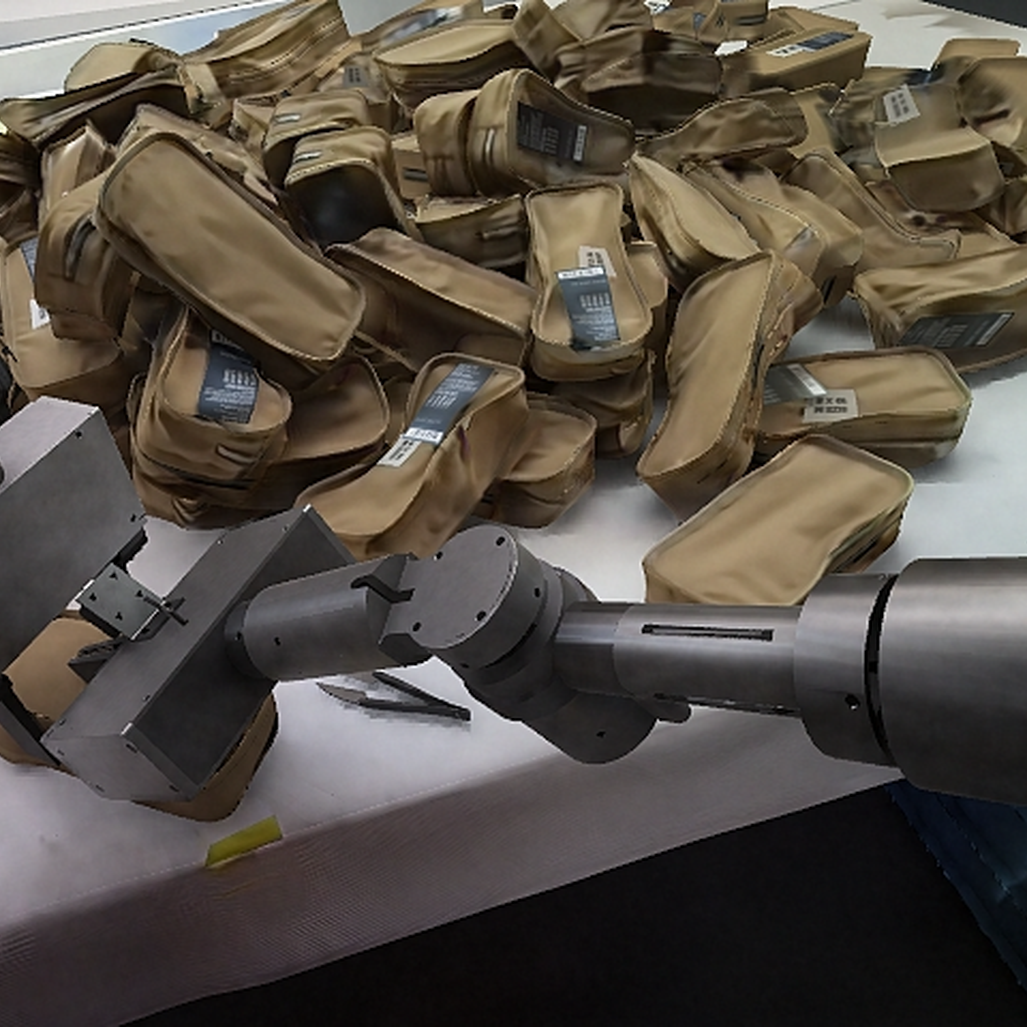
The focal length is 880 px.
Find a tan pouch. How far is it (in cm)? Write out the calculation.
Position in the image: (707, 330)
Edge pixels: (660, 498), (775, 250)
Span in pixels = √((775 - 660)² + (498 - 250)²) = 273 px
Physical span ≈ 20.2 cm
Depth = focal length · physical span / span in pixels = 880 · 20.2 / 273 = 65.1 cm
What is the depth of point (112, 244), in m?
0.610
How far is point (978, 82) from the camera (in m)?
0.930
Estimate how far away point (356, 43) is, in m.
1.143
